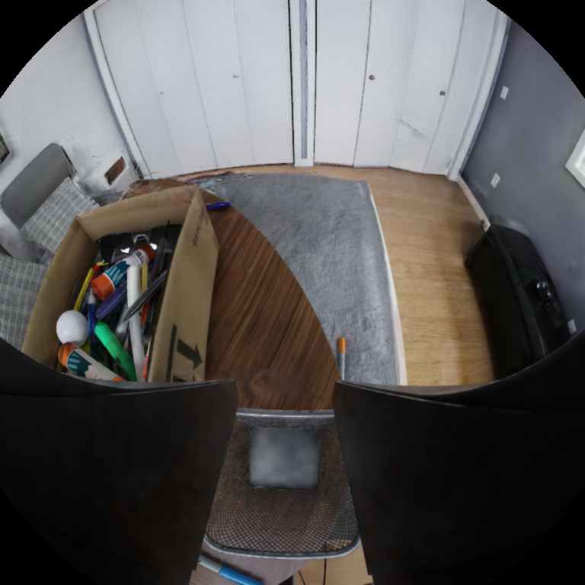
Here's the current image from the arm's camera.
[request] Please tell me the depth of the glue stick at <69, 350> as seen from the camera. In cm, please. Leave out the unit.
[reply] 16.5
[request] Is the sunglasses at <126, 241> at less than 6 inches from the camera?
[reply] No.
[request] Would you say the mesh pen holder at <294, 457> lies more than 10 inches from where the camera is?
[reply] No.
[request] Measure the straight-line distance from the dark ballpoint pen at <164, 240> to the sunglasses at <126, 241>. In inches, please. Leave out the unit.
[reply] 2.4
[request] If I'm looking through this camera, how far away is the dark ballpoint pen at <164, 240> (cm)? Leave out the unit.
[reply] 23.9
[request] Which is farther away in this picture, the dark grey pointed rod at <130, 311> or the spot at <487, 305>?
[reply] spot at <487, 305>
